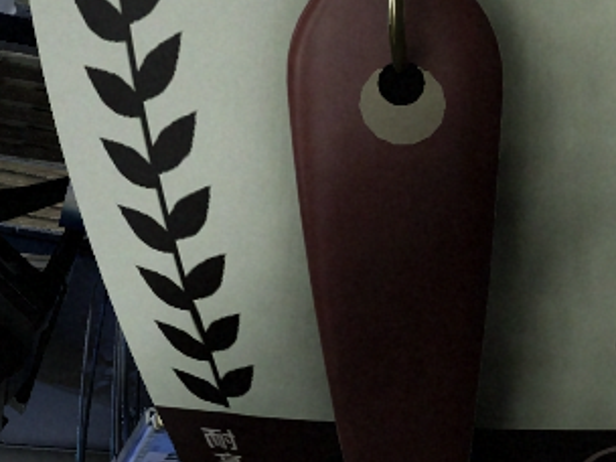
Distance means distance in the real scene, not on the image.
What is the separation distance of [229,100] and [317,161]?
11 millimetres

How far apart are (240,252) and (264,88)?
0.017 metres

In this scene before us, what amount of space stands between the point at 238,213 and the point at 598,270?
3.4 centimetres

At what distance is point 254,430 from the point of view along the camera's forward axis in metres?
0.069

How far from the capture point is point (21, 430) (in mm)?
1474

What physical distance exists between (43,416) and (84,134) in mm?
1578

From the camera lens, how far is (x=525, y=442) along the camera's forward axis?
5.9cm

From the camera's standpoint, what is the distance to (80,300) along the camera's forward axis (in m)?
0.892

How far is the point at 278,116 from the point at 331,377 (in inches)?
1.00

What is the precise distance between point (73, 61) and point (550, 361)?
5.6 centimetres

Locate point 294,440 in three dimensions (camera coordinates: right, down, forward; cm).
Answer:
(-0.2, 2.6, 6.8)

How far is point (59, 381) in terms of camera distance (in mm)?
1182

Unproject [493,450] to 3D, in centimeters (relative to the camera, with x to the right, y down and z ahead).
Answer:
(2.2, 2.6, 6.1)

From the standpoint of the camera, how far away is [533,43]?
0.039 metres

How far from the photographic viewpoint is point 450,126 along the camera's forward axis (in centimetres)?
3.8

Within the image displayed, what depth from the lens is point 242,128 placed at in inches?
1.94

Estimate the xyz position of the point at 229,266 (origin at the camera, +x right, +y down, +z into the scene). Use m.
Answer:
(-0.008, 0.003, 0.057)

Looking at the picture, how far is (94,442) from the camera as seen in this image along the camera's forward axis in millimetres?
1647
